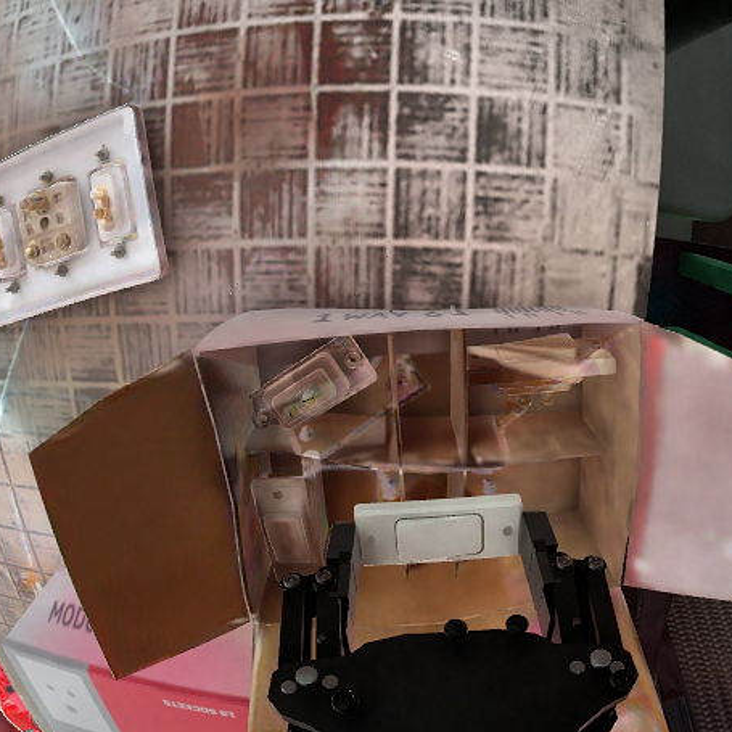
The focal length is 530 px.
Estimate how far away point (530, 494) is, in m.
0.257
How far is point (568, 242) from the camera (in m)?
0.220
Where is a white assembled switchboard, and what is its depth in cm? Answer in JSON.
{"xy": [45, 200], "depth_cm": 18.9}
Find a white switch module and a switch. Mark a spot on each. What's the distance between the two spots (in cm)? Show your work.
White switch module: at (483, 525), depth ≈ 17.4 cm
Switch: at (327, 385), depth ≈ 20.6 cm
Offset in the image plane ≈ 7.5 cm
Depth offset = 20.6 - 17.4 = 3.2 cm
Total distance = √(offset in the image plane² + depth offset²) = √(7.5² + 3.2²) = 8.2 cm
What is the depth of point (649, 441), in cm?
17.9
